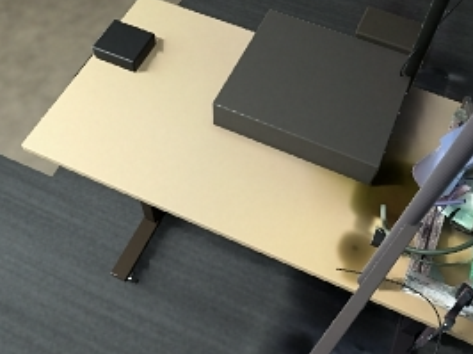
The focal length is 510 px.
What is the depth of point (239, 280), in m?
2.063
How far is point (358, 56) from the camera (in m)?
1.310
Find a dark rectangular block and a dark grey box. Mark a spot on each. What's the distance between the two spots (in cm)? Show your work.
Dark rectangular block: pixel (383, 32), depth ≈ 133.6 cm
Dark grey box: pixel (345, 100), depth ≈ 123.6 cm
Difference in the image plane ≈ 22.3 cm
Depth difference = 133.6 - 123.6 = 10.0 cm
Distance = sqrt(difference in the image plane^2 + depth difference^2) = sqrt(22.3^2 + 10.0^2) = 24.4 cm
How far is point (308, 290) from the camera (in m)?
2.039
